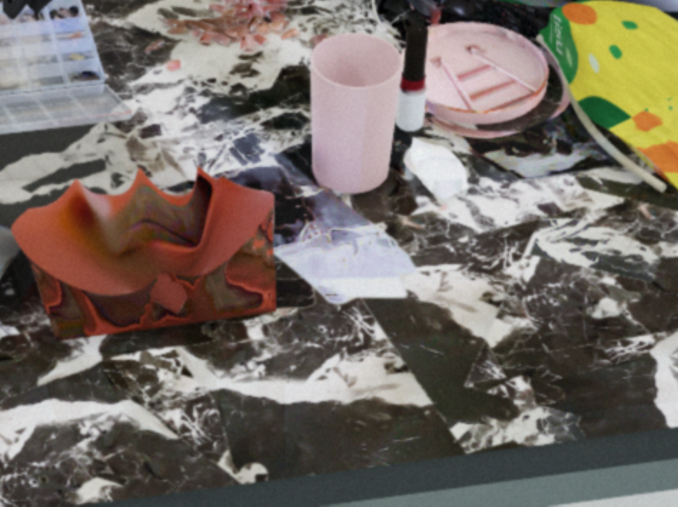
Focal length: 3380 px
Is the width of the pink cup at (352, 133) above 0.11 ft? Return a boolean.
True
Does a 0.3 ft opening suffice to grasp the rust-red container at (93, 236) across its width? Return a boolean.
False
